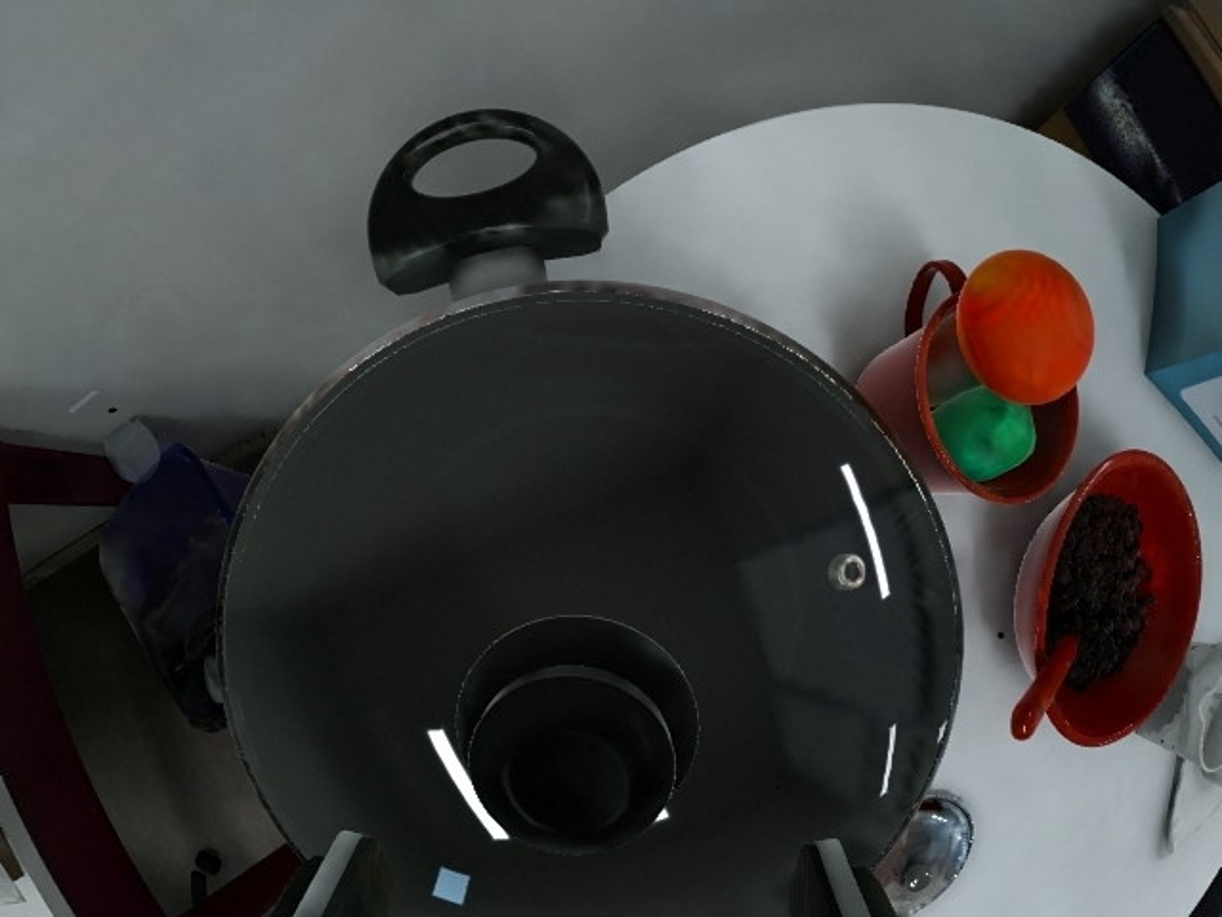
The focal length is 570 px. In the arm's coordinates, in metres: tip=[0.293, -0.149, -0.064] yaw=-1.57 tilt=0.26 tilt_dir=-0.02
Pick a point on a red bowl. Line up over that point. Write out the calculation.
Red bowl: at (1117, 474)
Going straight down, the gripper lands at: (591, 781)
Gap right in the image ≈ 0.287 m
Gap up in the image ≈ 0.082 m
Image right, in the arm's axes = (cos(yaw), sin(yaw)) = (cos(-1.57), sin(-1.57)) = (0.001, -1.000)
Image up, in the arm's axes = (-sin(yaw), cos(yaw)) = (1.000, 0.001)
Move = gap right × image right + gap up × image up = 0.287 × (0.001, -1.000) + 0.082 × (1.000, 0.001) = (0.082, -0.287) m
New position = tip + move = (0.293, -0.149) + (0.082, -0.287) = (0.375, -0.436) m
Distance to move = √(0.082² + (-0.287)²) = 0.298 m
Lined up before the move (within 0.02 m)? 0.298 ≥ 0.02, so no
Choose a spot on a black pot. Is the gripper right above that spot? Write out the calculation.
Black pot: at (501, 220)
Going straight down, the gripper lands at: (591, 781)
Gap right in the image ≈ -0.029 m
Gap up in the image ≈ 0.159 m
Image right, in the arm's axes = (cos(yaw), sin(yaw)) = (cos(-1.57), sin(-1.57)) = (0.001, -1.000)
Image up, in the arm's axes = (-sin(yaw), cos(yaw)) = (1.000, 0.001)
Move = gap right × image right + gap up × image up = -0.029 × (0.001, -1.000) + 0.159 × (1.000, 0.001) = (0.159, 0.029) m
New position = tip + move = (0.293, -0.149) + (0.159, 0.029) = (0.452, -0.120) m
Distance to move = √(0.159² + 0.029²) = 0.162 m
Lined up (within 0.02 m)? 0.162 ≥ 0.02, so no
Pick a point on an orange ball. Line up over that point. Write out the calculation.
Orange ball: at (1007, 325)
Going straight down, the gripper lands at: (591, 781)
Gap right in the image ≈ 0.142 m
Gap up in the image ≈ 0.131 m
Image right, in the arm's axes = (cos(yaw), sin(yaw)) = (cos(-1.57), sin(-1.57)) = (0.001, -1.000)
Image up, in the arm's axes = (-sin(yaw), cos(yaw)) = (1.000, 0.001)
Move = gap right × image right + gap up × image up = 0.142 × (0.001, -1.000) + 0.131 × (1.000, 0.001) = (0.131, -0.142) m
New position = tip + move = (0.293, -0.149) + (0.131, -0.142) = (0.424, -0.291) m
Distance to move = √(0.131² + (-0.142)²) = 0.193 m
Lined up before the move (within 0.02 m)? 0.193 ≥ 0.02, so no
